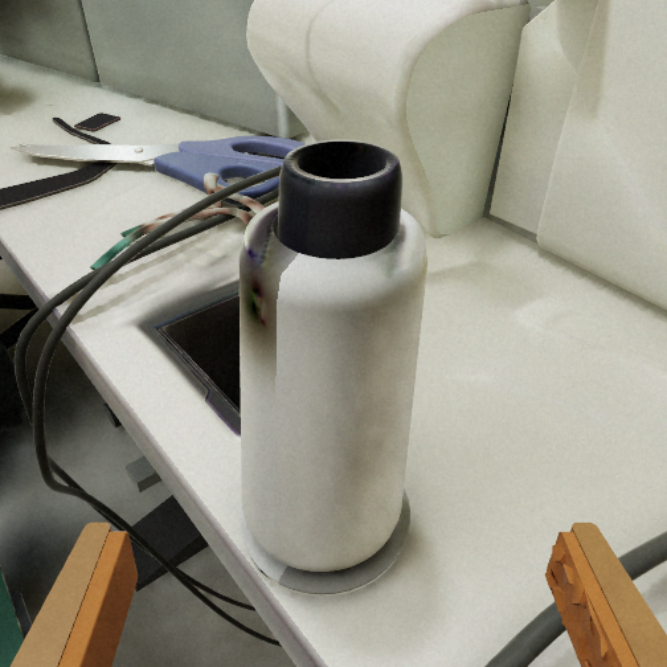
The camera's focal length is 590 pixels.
What is the distance between the white cylinder @ (x=301, y=470) and the cord @ (x=535, y=642), measured point to point?
Answer:
About 2.8 inches, straight-line.
Tell me the depth offset from the white cylinder @ (x=301, y=470) to pixel (x=600, y=400).
Answer:
Just about 3.7 inches.
Compare the depth of the blue handled scissors @ (x=177, y=164) and the cord @ (x=535, y=642); which is closer to the camera?
Answer:
The cord is closer.
From the camera's point of view, how much farther is pixel (x=661, y=399) than pixel (x=274, y=584)?
Answer:
Estimated 2.6 inches.
Please report the distance between the lens and pixel (x=213, y=12).
Answer:
That's 16.5 inches.
How far off is pixel (x=248, y=455) from whoever took this picture?
Answer:
6.3 inches, roughly.
Depth estimate for pixel (x=41, y=69), please.
Answer:
The camera is 22.6 inches from pixel (x=41, y=69).
